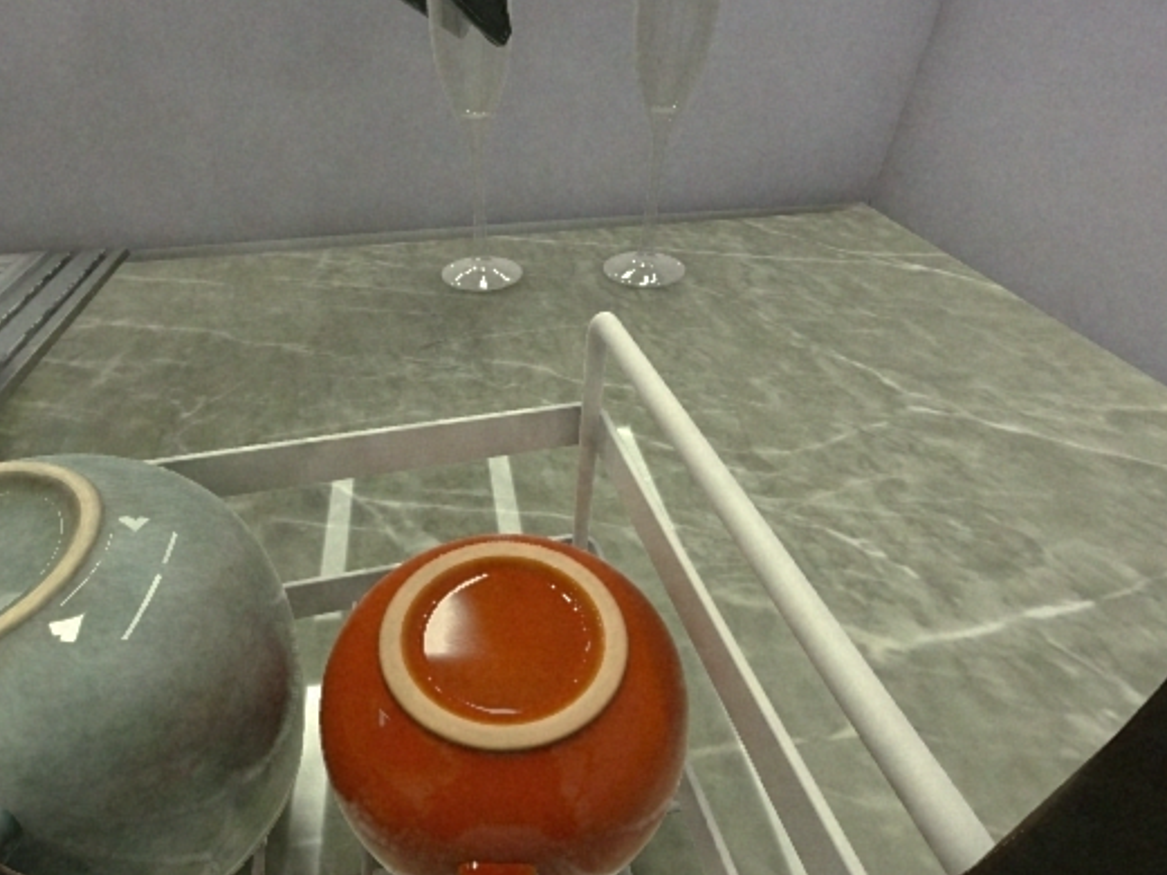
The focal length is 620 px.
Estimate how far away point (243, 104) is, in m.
0.510
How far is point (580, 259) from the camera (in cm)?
52.8
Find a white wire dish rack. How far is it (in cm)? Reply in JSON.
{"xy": [723, 669], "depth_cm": 11.8}
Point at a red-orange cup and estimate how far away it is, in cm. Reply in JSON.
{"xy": [515, 716], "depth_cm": 11.4}
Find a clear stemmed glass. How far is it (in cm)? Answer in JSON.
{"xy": [667, 57], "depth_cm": 38.8}
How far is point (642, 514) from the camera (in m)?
0.149
